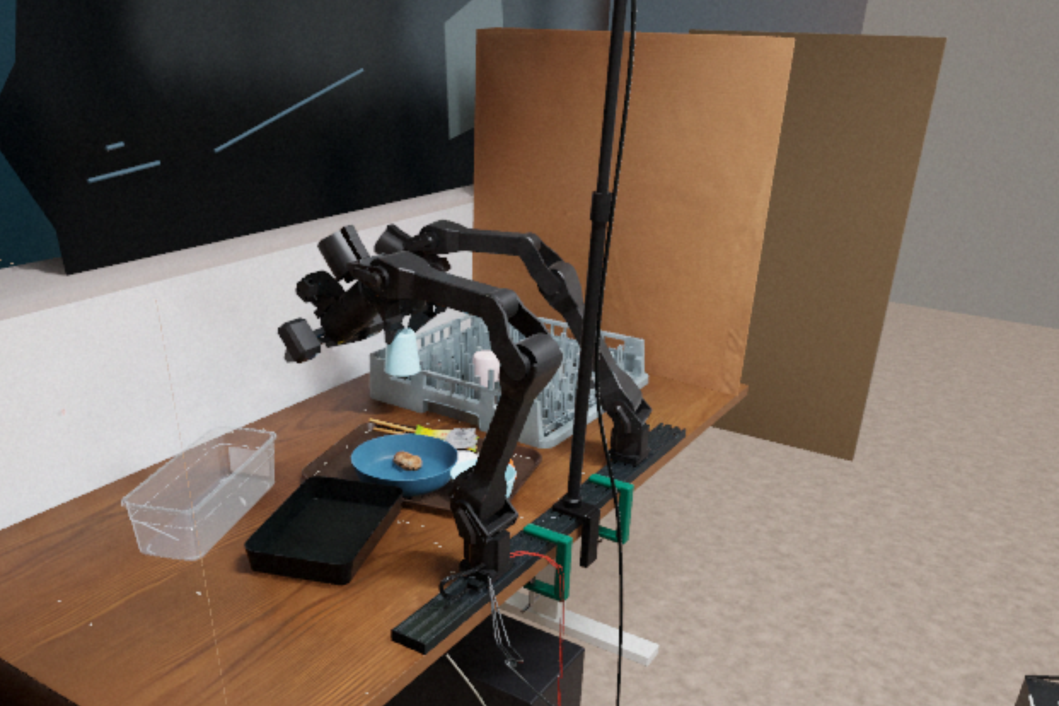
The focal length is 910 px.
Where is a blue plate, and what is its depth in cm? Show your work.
Location: (442, 456)
Edges: (353, 464), (456, 464)
Apparent size = 456 - 353 = 103 px
Real size ≈ 19.5 cm
Distance from the camera = focal length · real size / apparent size = 910 · 19.5 / 103 = 172.3 cm
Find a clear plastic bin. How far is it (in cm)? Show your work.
Location: (236, 485)
Edges: (138, 547), (276, 436)
Apparent size = √((276 - 138)² + (547 - 436)²) = 177 px
Real size ≈ 31.7 cm
Distance from the camera = focal length · real size / apparent size = 910 · 31.7 / 177 = 163.0 cm
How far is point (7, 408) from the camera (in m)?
1.50
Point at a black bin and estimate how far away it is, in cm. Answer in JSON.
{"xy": [338, 548], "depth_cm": 150.5}
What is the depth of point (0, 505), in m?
1.53
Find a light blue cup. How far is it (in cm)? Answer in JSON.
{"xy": [401, 347], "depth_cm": 187.2}
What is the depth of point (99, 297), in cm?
158.1
